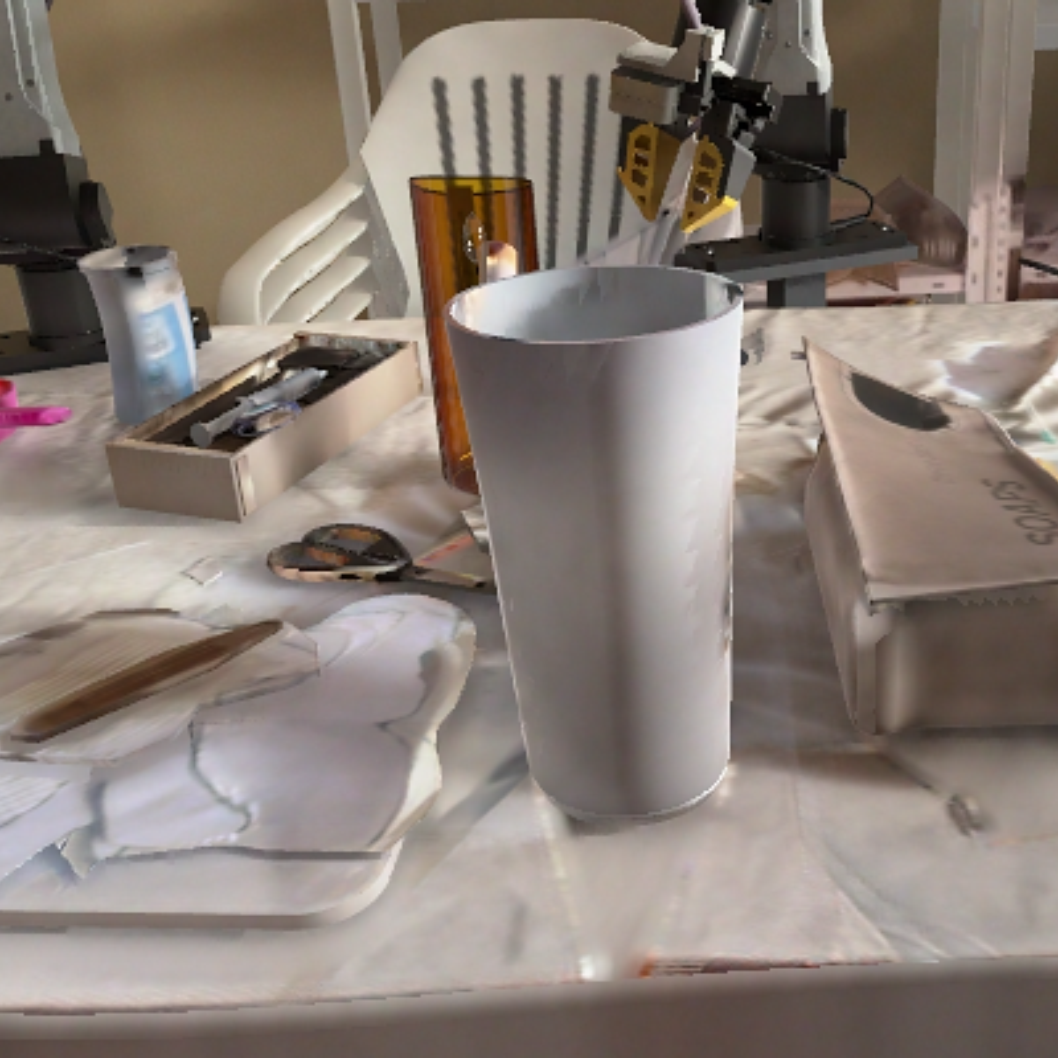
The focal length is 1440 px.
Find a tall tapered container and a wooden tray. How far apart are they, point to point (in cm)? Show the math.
Tall tapered container: pixel (596, 572), depth: about 50.4 cm
Wooden tray: pixel (263, 464), depth: about 84.4 cm
Gap in the image plane: about 22.3 cm
Depth gap = 84.4 - 50.4 = 34.0 cm
Distance = sqrt(gap in the image plane^2 + depth gap^2) = sqrt(22.3^2 + 34.0^2) = 40.7 cm
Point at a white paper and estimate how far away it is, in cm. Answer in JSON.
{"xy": [125, 818], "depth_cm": 55.6}
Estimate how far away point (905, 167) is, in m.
2.472
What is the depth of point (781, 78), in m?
1.208
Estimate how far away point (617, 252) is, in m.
1.741
